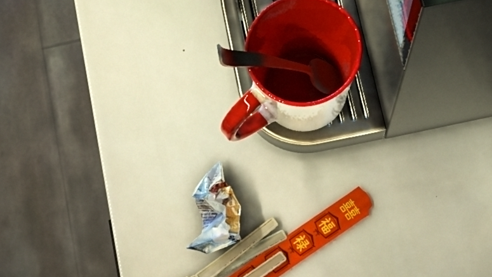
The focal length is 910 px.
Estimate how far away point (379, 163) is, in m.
0.827
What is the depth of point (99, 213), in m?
1.679
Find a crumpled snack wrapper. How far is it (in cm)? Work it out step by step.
Location: (221, 227)
Opposite edges: (213, 252), (222, 168)
Apparent size = √((222 - 213)² + (252 - 168)²) = 84 px
True size ≈ 7.3 cm
Distance from the camera = focal length · true size / apparent size = 910 · 7.3 / 84 = 79.1 cm
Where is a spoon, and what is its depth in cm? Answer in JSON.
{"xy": [322, 70], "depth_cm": 78.5}
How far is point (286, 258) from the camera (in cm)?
79.8
